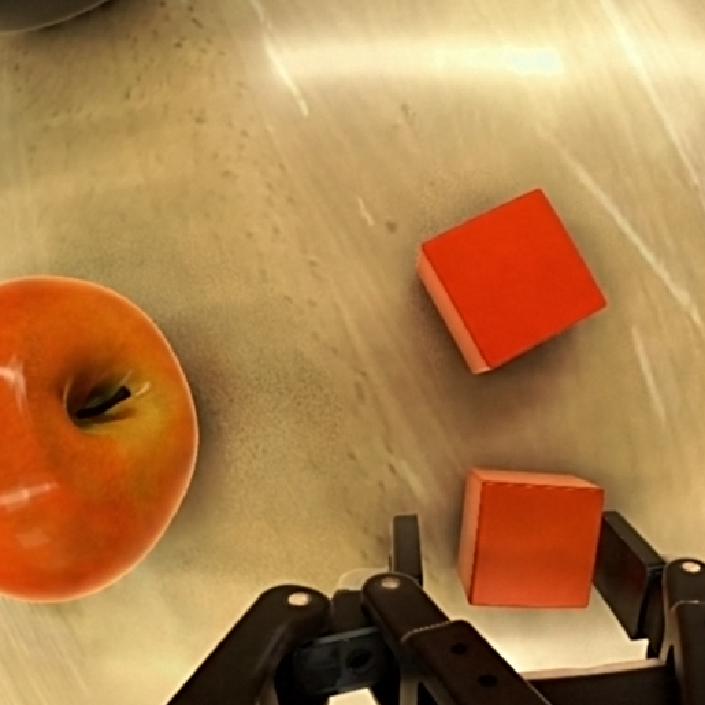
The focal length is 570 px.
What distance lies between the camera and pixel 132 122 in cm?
17.6

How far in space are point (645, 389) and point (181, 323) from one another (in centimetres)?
14.4

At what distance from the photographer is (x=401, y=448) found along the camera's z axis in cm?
16.2

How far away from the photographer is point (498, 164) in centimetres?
16.7

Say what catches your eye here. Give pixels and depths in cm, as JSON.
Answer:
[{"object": "red apple", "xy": [22, 431], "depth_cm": 9.5}, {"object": "red block", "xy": [483, 288], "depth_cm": 13.6}]

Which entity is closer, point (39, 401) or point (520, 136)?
point (39, 401)

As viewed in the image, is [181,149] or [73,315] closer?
[73,315]

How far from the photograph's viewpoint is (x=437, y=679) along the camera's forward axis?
72 millimetres

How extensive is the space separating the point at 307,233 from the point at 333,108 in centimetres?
4.3

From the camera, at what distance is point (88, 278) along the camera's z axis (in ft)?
0.57

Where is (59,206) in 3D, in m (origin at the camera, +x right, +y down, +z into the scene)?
(-0.102, -0.052, 0.176)

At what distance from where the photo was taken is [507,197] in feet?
0.54

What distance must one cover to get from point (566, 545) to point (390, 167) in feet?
0.39

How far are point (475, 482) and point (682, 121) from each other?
0.476 ft

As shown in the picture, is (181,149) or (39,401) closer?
(39,401)

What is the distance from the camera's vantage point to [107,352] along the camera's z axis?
11.7 centimetres

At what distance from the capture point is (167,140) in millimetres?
175

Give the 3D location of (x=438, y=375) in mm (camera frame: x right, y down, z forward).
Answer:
(25, 7, 163)
